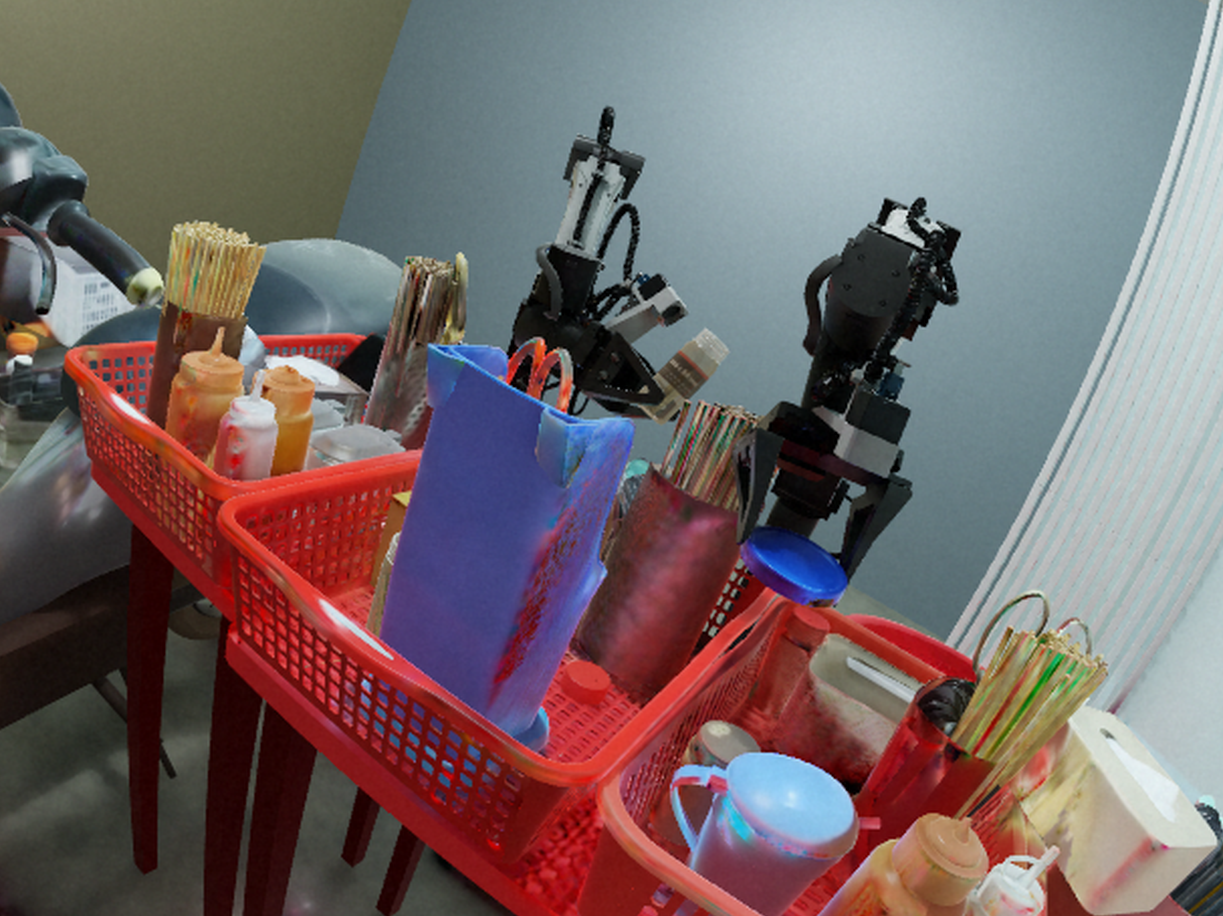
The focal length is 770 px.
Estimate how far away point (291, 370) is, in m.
0.640
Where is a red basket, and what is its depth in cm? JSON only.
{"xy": [614, 868], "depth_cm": 41.2}
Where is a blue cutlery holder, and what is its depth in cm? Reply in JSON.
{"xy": [507, 574], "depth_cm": 44.1}
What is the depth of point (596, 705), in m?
0.656
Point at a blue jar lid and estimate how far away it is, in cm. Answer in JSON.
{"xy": [798, 557], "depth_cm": 52.3}
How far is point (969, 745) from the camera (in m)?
0.478
